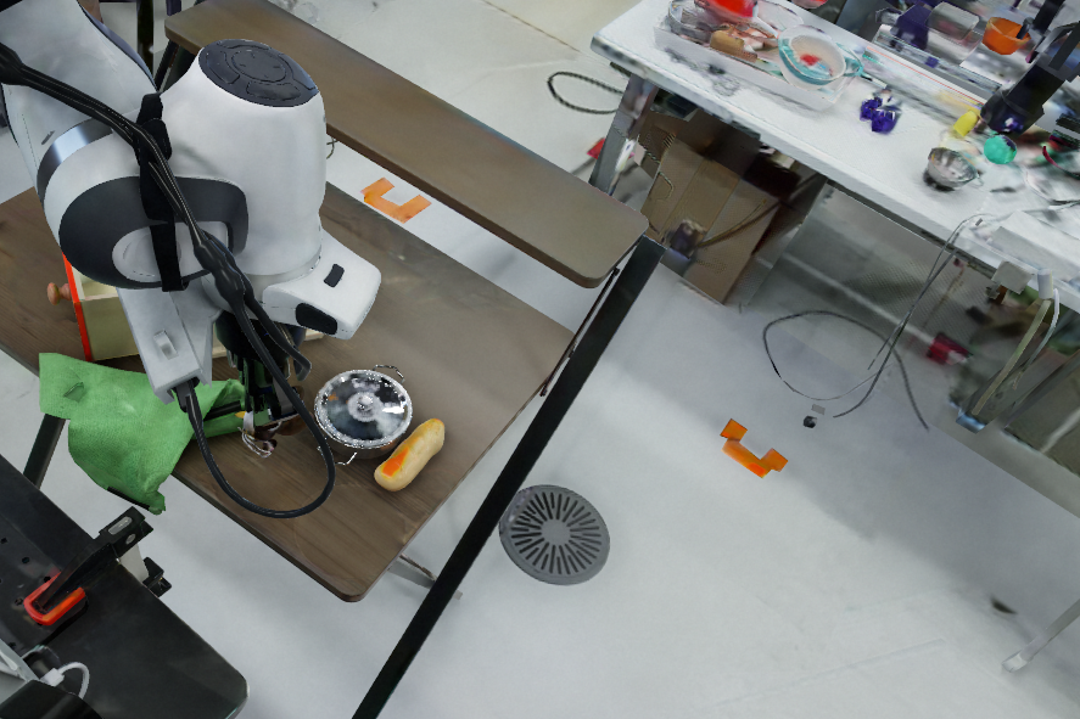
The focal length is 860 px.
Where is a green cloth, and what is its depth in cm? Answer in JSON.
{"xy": [144, 449], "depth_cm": 82.7}
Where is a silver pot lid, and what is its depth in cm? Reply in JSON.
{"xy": [343, 405], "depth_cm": 87.7}
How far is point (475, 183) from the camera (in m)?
0.971
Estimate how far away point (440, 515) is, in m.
1.688
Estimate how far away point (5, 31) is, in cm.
49.4
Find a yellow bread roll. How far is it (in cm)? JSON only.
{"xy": [403, 458], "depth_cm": 86.3}
